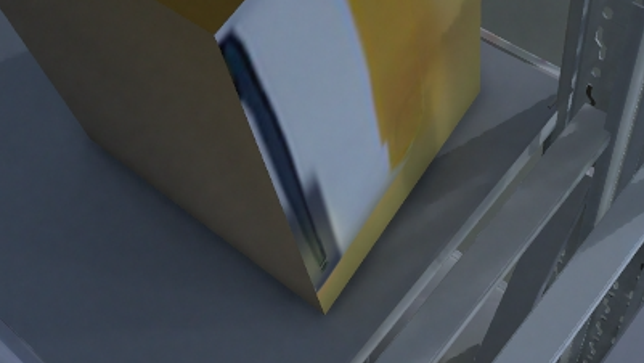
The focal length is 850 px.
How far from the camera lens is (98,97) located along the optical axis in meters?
0.520

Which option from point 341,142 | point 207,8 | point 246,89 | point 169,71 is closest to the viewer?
point 207,8

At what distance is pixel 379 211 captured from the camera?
54.6cm

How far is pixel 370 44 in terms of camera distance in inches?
16.81

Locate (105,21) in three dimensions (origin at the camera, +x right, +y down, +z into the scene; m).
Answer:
(-0.101, -0.074, 0.393)

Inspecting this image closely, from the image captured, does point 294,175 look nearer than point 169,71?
No

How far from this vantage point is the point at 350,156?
18.43 inches

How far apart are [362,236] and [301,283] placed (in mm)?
50

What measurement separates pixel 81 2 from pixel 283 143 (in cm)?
11.6

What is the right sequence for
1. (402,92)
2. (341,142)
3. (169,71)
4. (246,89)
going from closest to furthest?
1. (246,89)
2. (169,71)
3. (341,142)
4. (402,92)

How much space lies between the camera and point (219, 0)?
1.054ft

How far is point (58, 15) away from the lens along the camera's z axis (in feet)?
1.446

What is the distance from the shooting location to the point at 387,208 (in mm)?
556

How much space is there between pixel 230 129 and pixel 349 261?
180mm

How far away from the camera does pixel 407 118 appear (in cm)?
51.5

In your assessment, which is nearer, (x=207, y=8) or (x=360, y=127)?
(x=207, y=8)

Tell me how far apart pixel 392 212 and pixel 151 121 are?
17.9cm

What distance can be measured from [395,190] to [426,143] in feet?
0.128

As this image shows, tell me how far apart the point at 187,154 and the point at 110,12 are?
0.118 metres

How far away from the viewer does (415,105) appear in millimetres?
517

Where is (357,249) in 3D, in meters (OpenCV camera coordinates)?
(0.023, 0.044, 0.542)

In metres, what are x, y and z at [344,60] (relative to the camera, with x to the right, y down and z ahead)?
(0.011, -0.059, 0.411)

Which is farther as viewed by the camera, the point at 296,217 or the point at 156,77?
the point at 296,217
